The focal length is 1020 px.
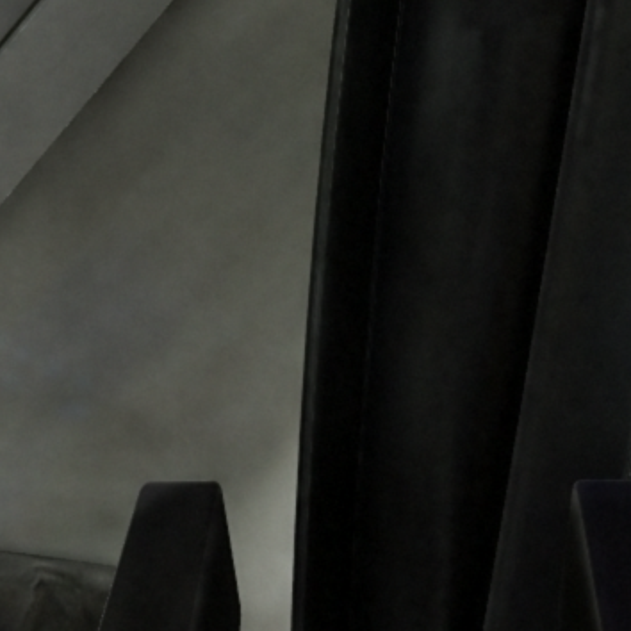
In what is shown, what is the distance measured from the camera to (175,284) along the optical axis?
636mm

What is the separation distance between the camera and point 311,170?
63.5 cm

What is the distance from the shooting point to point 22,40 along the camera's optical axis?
0.48 meters

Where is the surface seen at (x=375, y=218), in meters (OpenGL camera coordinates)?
(0.010, 0.016, -0.166)

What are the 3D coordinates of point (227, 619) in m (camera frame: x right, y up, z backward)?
(-0.008, -0.028, -0.099)

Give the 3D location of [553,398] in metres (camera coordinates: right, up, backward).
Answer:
(0.028, -0.010, -0.118)

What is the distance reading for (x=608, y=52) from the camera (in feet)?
0.39

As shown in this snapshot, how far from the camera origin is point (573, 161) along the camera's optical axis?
0.391ft

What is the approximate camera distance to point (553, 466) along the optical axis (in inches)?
4.62

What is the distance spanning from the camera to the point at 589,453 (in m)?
0.12

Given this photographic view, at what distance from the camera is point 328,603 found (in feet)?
0.51

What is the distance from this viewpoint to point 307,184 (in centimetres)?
64.1
